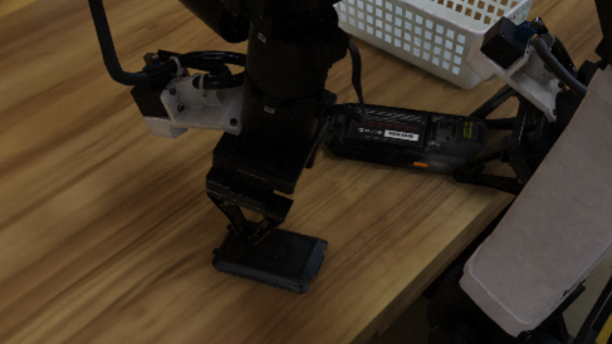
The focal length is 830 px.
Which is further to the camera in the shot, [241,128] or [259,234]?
[259,234]

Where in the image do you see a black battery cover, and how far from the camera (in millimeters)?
(277, 263), 696 millimeters

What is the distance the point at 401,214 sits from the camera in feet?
2.469

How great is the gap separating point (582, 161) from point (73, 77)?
0.637 meters

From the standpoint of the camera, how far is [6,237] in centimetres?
72.4

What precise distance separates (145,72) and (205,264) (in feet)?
0.620

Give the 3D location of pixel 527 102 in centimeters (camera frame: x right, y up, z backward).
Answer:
(19.8, 6.3, -74.4)

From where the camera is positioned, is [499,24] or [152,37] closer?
[499,24]

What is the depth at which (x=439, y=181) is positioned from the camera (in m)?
0.784

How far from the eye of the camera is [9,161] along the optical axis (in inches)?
31.30

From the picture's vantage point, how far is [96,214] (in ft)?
2.449

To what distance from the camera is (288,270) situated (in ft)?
2.267

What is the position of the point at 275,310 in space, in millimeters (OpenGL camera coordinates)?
(-24, -113, -672)

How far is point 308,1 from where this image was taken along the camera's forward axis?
0.467 meters

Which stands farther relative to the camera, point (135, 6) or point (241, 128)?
point (135, 6)

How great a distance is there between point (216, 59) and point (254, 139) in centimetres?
7.4

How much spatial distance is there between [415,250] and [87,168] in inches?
12.55

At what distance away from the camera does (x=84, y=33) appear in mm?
953
